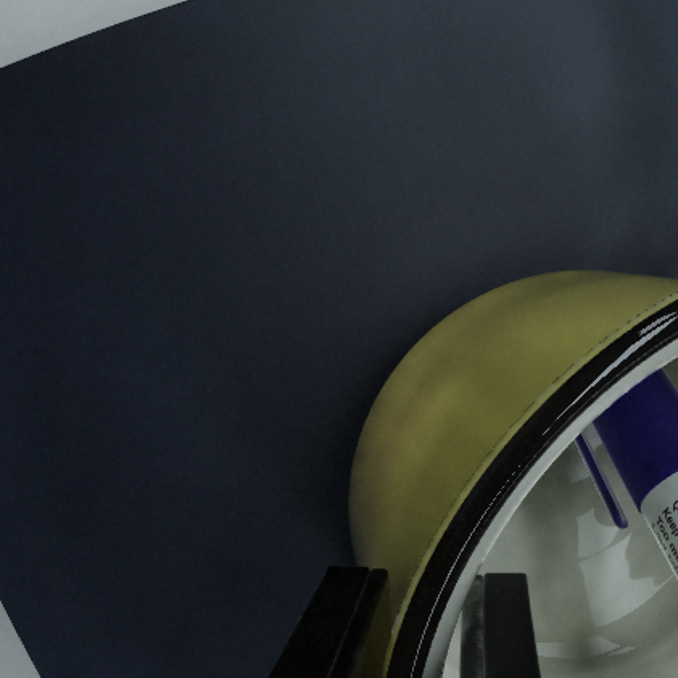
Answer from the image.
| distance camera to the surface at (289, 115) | 15 centimeters. |
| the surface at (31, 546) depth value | 15 centimeters. |
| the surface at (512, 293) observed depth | 13 centimeters. |
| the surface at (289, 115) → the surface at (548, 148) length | 5 centimeters. |
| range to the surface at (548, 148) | 15 centimeters. |
